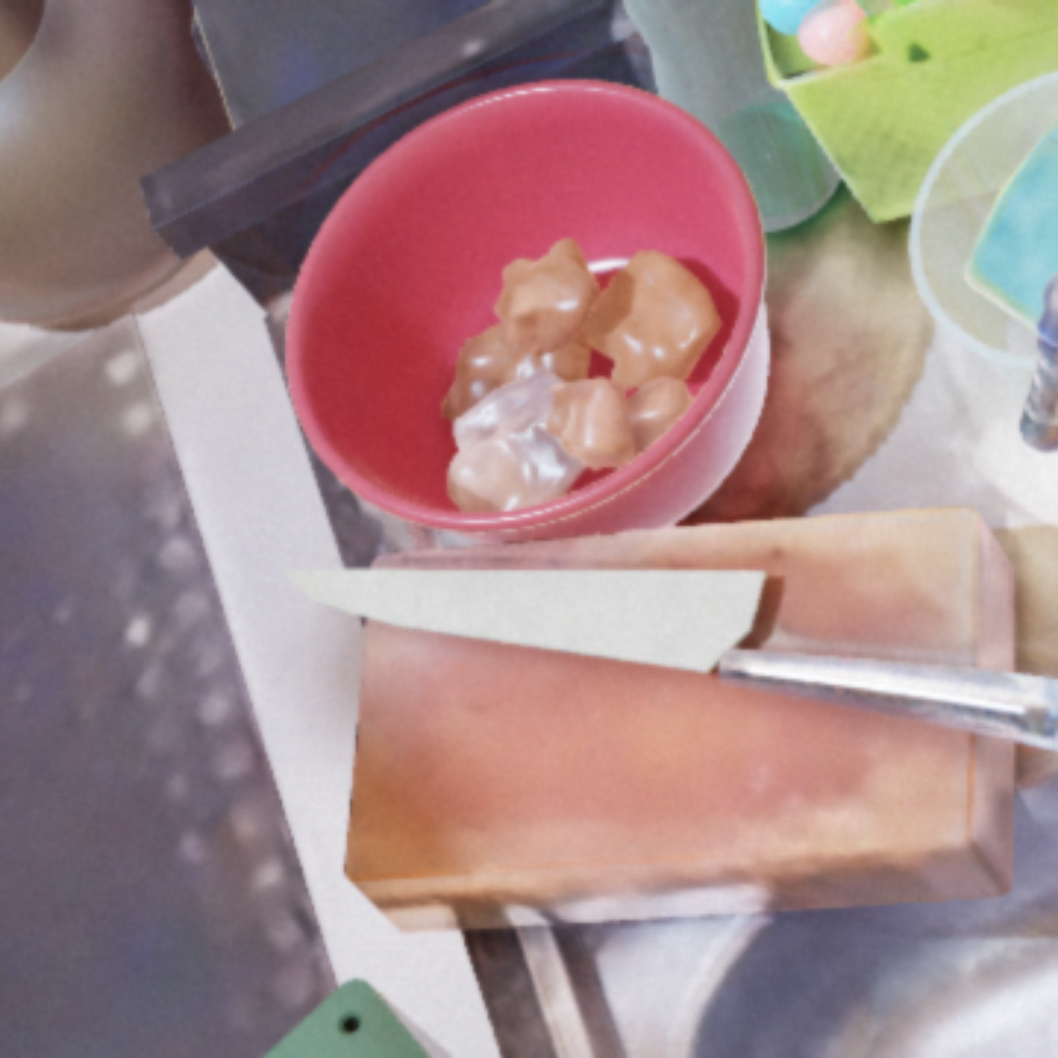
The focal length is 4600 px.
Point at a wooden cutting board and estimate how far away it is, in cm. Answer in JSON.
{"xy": [753, 777], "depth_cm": 169.7}
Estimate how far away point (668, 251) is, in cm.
187.3
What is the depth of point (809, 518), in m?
1.745
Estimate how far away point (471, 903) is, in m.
1.734
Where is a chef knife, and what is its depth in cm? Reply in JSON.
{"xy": [592, 606], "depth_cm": 174.2}
